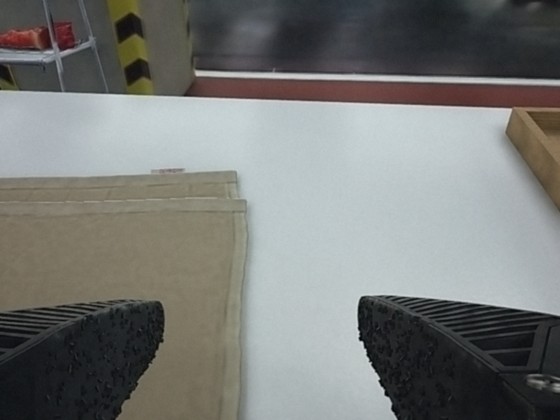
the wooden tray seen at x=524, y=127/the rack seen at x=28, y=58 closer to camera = wooden tray
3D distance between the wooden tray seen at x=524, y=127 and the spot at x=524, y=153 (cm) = 2.2
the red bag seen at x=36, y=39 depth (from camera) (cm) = 175.9
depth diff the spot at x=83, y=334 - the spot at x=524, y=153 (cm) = -29.8
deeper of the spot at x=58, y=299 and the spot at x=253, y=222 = spot at x=253, y=222
